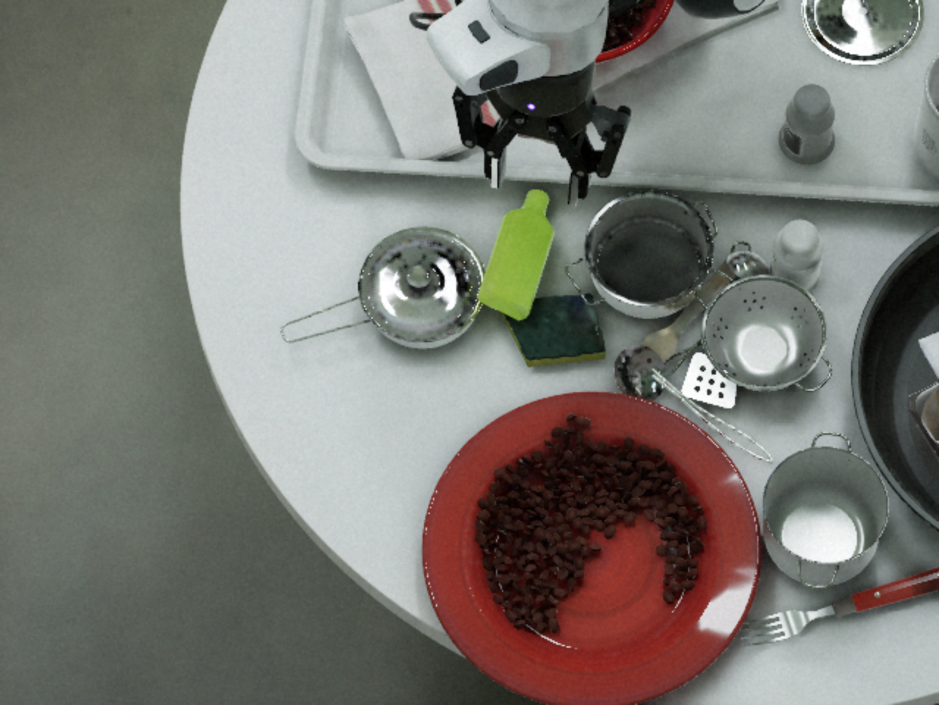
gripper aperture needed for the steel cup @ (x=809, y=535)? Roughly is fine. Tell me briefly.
Around 10 centimetres across.

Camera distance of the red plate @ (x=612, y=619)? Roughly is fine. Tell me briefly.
Approximately 273 centimetres.

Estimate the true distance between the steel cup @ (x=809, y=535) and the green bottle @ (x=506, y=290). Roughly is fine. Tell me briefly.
Roughly 30 centimetres.

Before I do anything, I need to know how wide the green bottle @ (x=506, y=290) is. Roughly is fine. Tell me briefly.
Somewhere near 4 centimetres.

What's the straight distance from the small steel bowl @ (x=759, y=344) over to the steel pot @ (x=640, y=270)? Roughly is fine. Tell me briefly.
That's roughly 11 centimetres.

